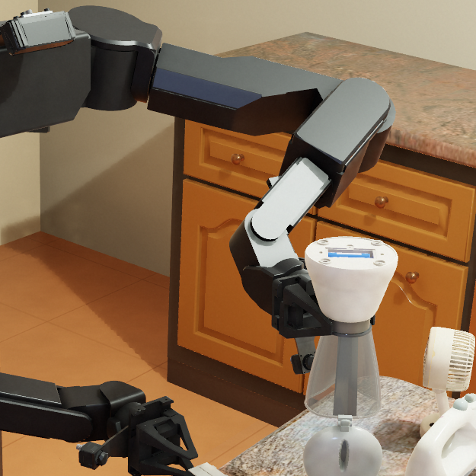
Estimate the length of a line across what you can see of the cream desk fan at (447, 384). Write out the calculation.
True size ≈ 6.1 cm
Opposite edges: (422, 381), (467, 387)
Apparent size = √((467 - 422)² + (387 - 381)²) = 45 px
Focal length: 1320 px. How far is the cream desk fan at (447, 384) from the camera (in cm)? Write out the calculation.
Distance = focal length · true size / apparent size = 1320 · 6.1 / 45 = 178.9 cm
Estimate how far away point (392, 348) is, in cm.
325.9
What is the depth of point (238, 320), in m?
3.522
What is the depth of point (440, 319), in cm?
314.7
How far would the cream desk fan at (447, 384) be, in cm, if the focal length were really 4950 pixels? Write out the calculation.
Distance = focal length · true size / apparent size = 4950 · 6.1 / 45 = 671.0 cm
